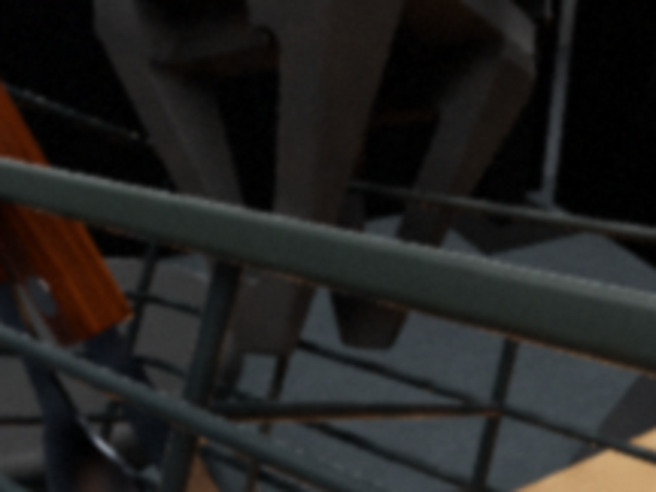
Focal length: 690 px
The camera's distance to the point at 490,235 is greater than its distance to the point at 153,405 by six feet.
Between the point at 153,405 and the point at 490,235, the distance is six feet.
Weighing the point at 13,25 against the point at 642,365 for camera distance, the nearer is the point at 642,365.
Of the point at 536,7 and the point at 305,396, the shallower in depth is the point at 536,7.
Measured from the camera, the point at 344,375 is four feet away.
